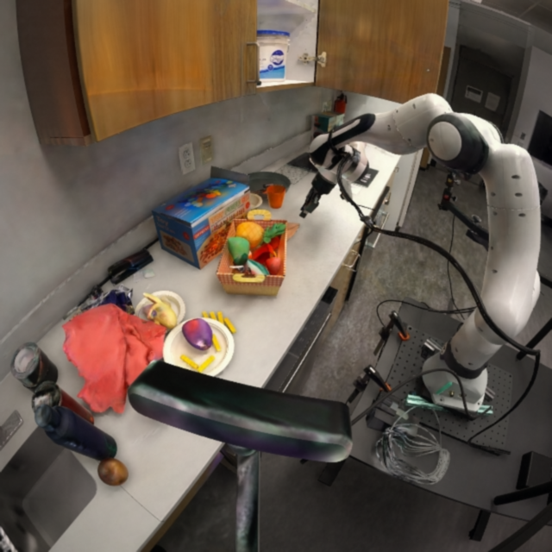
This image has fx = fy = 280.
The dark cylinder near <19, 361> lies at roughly 48.2 cm from the camera.
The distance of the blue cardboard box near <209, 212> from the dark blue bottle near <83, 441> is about 66.8 cm.
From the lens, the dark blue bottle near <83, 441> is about 34.6 cm away.
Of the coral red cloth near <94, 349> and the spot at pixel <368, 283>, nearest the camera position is the coral red cloth near <94, 349>.
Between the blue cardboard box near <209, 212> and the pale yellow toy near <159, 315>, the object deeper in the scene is the blue cardboard box.
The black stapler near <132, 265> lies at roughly 83.1 cm from the camera.
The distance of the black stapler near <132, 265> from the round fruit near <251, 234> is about 41.1 cm.
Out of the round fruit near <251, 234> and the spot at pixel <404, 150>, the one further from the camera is the round fruit near <251, 234>.
